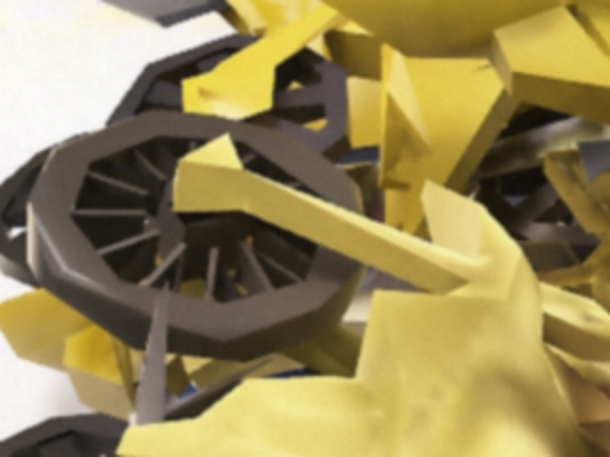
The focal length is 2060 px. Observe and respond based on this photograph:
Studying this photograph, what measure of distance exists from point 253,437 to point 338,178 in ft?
0.149

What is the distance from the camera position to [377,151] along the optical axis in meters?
0.361

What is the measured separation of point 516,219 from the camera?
0.313 meters

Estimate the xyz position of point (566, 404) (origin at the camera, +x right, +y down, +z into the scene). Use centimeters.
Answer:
(2.6, 1.7, 20.4)

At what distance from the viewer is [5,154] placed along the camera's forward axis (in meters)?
0.422

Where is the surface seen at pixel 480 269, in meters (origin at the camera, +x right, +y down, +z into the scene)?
(0.018, 0.004, 0.210)

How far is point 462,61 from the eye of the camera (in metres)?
0.308

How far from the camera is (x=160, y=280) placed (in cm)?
21.6

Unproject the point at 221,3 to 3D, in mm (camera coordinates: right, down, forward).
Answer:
(-15, -41, 375)

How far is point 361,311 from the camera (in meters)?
0.303

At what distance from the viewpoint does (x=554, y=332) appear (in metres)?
0.212

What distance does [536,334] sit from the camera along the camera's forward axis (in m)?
0.210

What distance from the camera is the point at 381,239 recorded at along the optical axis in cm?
21.2

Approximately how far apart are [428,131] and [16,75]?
0.163 m

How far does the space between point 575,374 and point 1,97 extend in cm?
24.8
